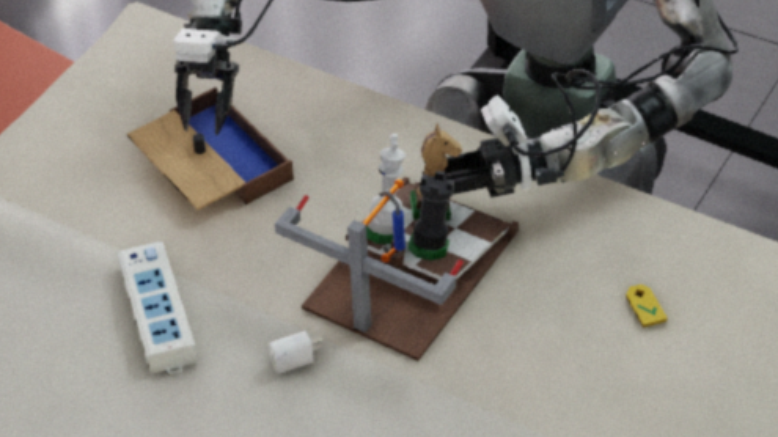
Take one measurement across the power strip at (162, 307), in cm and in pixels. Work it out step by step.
Actual size ~ 5.9 cm
Edge pixels: (133, 316), (182, 302)
Size in pixels = sqrt((182 - 133)**2 + (316 - 302)**2) = 51 px
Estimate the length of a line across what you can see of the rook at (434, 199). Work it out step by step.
Actual size ~ 9.2 cm
Edge pixels: (428, 249), (438, 171)
Size in pixels = sqrt((438 - 428)**2 + (249 - 171)**2) = 79 px
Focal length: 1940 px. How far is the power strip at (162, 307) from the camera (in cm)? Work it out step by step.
Depth = focal length * actual size / size in pixels = 1940 * 5.9 / 51 = 224.4 cm
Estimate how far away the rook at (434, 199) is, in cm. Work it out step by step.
Depth = focal length * actual size / size in pixels = 1940 * 9.2 / 79 = 225.9 cm
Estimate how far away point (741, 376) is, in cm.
217.2
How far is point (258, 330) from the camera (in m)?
2.270
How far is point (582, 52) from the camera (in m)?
2.504
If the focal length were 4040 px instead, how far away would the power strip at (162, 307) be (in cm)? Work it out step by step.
Depth = focal length * actual size / size in pixels = 4040 * 5.9 / 51 = 467.4 cm
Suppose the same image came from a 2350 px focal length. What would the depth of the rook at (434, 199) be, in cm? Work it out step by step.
Depth = focal length * actual size / size in pixels = 2350 * 9.2 / 79 = 273.7 cm
